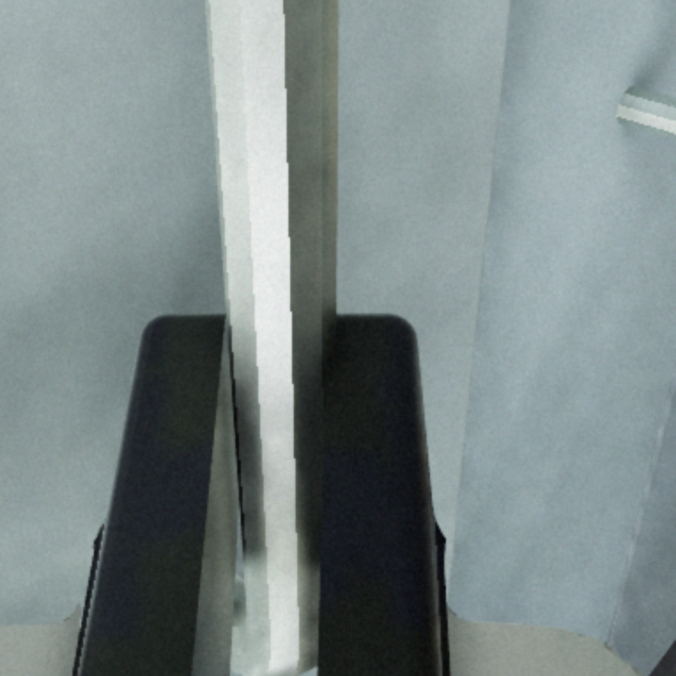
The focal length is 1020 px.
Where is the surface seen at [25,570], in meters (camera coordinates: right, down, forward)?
(-0.031, 0.023, 0.101)

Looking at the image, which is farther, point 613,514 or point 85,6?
point 613,514

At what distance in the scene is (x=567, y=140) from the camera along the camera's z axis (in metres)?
0.195

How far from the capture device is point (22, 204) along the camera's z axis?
0.275ft

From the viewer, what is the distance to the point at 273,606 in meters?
0.087

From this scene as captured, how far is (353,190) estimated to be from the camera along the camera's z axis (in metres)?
0.119

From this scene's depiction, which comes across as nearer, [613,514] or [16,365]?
[16,365]

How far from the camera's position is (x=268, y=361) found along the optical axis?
7.2 centimetres

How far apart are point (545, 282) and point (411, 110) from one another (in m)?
0.099

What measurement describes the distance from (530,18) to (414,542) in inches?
4.97

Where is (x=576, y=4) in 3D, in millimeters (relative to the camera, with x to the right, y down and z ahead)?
(41, -58, 177)

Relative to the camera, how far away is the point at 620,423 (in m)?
0.293

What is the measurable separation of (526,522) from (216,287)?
0.177m

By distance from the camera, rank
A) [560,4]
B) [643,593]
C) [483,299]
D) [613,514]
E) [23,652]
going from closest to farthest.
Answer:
[23,652] → [560,4] → [483,299] → [613,514] → [643,593]

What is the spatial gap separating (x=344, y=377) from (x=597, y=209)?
160 mm

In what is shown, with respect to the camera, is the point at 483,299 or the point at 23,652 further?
the point at 483,299

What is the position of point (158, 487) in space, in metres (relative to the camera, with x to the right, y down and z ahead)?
(-0.011, 0.009, 0.064)

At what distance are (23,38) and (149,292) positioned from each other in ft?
0.095

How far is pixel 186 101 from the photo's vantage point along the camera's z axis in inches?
3.68

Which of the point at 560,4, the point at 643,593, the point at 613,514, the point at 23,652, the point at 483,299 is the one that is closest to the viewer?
the point at 23,652

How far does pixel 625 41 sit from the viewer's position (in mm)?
198

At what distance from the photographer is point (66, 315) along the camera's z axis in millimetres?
92
